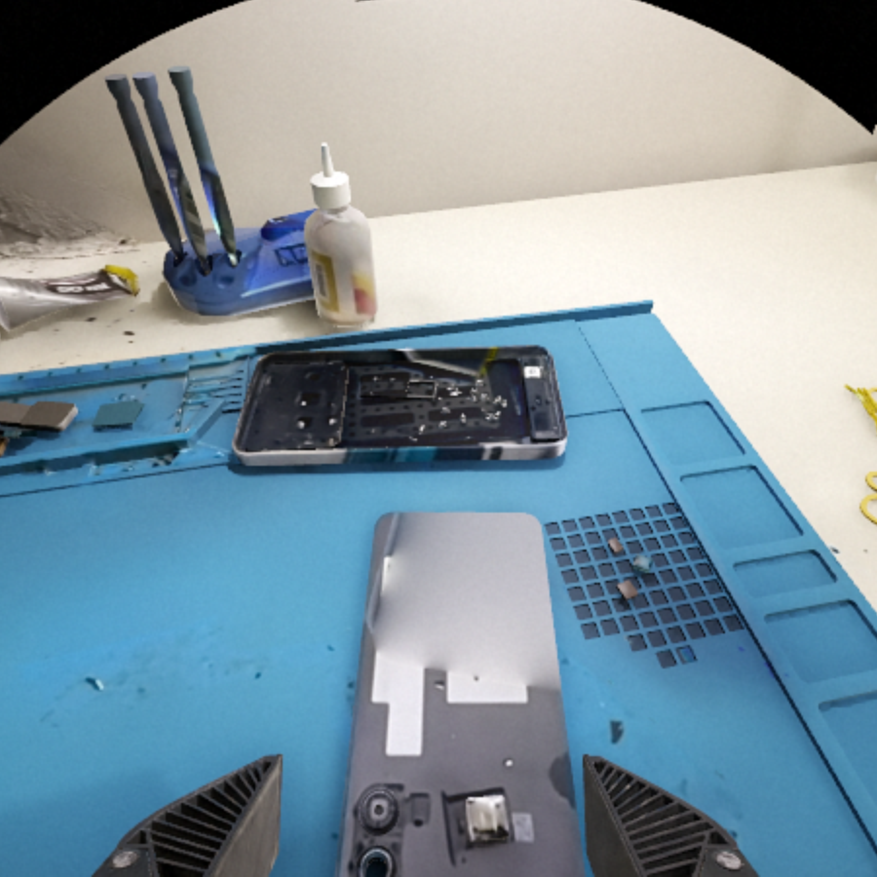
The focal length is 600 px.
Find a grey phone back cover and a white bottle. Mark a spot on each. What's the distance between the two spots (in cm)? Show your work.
Grey phone back cover: pixel (447, 790), depth ≈ 18.8 cm
White bottle: pixel (343, 277), depth ≈ 34.2 cm
Difference across the image ≈ 20.4 cm
Depth difference = 34.2 - 18.8 = 15.4 cm
Total distance = sqrt(difference across the image^2 + depth difference^2) = sqrt(20.4^2 + 15.4^2) = 25.6 cm
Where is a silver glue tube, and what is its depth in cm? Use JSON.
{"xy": [20, 308], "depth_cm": 35.2}
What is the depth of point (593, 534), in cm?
26.1
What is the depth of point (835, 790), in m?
0.191
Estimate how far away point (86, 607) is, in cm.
23.6
